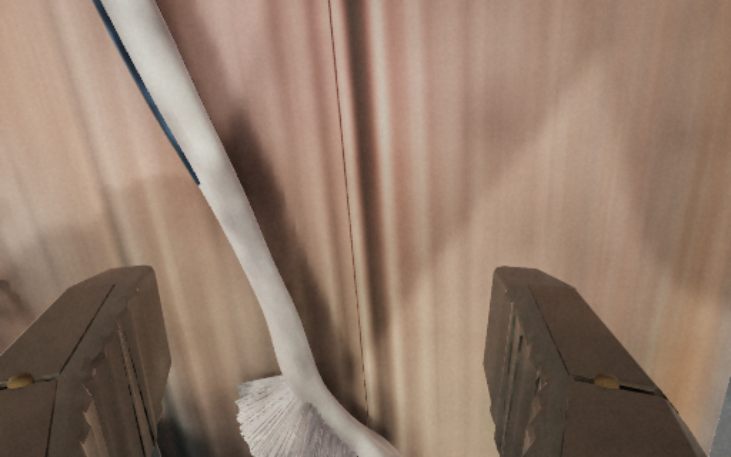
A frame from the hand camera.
Camera-to-pixel [239, 170] range? [mm] Number only.
222

100 mm — is pixel [648, 280] closer than that to the camera?
No.

What depth would a depth sensor at the camera report for pixel [243, 339]? [mm] Number only.
258

What's the depth of pixel [598, 347] in this frame? [mm] Number only.
92

What is the distance between the camera and pixel [417, 70]? [mm] Number only.
206

Determine whether pixel [257, 397] is positioned farther from the camera than pixel [718, 34].
Yes.

Estimate, in the real 3D scene, the distance from pixel [417, 70] to pixel [239, 170]. [mm] Number only.
70

